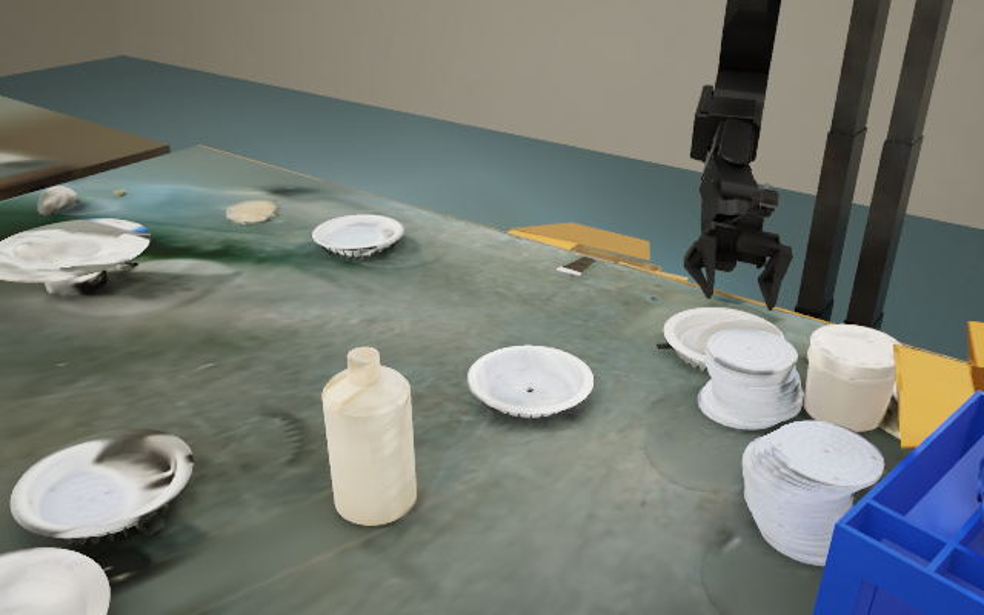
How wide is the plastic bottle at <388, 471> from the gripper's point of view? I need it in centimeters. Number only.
8.8
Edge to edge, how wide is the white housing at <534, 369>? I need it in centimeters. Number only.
16.3
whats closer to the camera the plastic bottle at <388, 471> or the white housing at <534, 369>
plastic bottle
